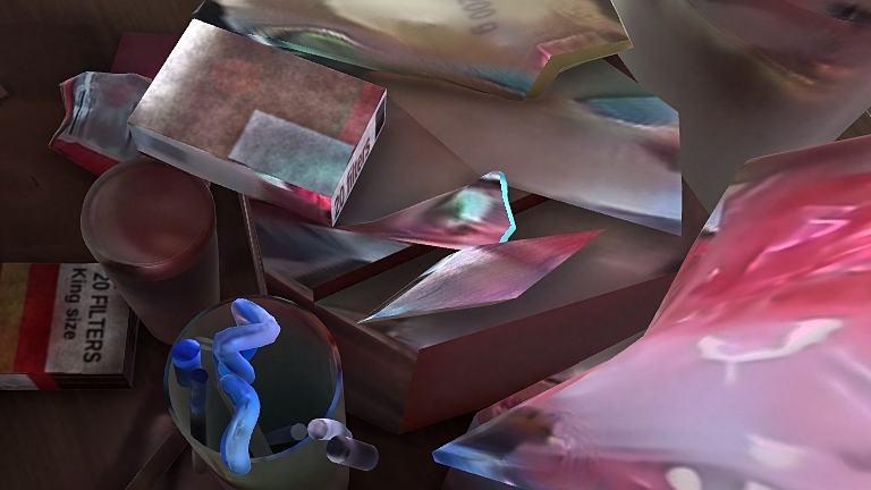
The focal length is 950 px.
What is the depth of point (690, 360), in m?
0.31
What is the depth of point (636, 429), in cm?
30.0
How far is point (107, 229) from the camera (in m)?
0.39
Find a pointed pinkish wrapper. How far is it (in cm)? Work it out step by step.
Position in the image: (496, 268)
Opposite edges: (475, 246), (483, 306)
Size in pixels = √((483 - 475)² + (306 - 246)²) = 61 px
Actual size ≈ 2.3 cm
Distance = focal length · actual size / size in pixels = 950 · 2.3 / 61 = 35.8 cm
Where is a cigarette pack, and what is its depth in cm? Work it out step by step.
Position in the image: (301, 106)
Opposite edges: (153, 80), (366, 160)
Size in pixels = √((366 - 153)² + (160 - 80)²) = 228 px
Actual size ≈ 8.7 cm
Distance = focal length · actual size / size in pixels = 950 · 8.7 / 228 = 36.2 cm
